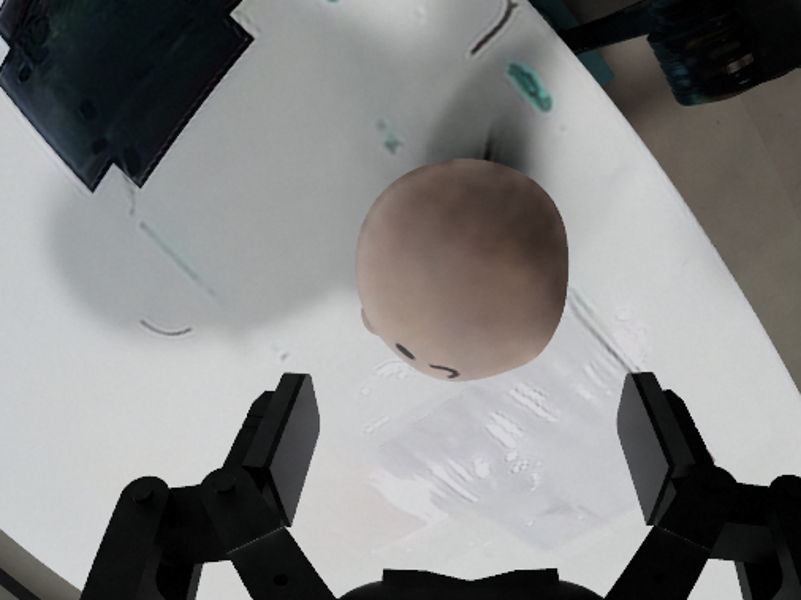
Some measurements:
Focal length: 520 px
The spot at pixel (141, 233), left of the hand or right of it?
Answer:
left
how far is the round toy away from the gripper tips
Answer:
2.1 inches
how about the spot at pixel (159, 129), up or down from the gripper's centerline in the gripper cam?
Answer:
up
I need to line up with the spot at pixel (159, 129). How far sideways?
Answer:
6.1 inches to the left
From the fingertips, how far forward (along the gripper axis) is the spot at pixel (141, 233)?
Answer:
4.7 inches
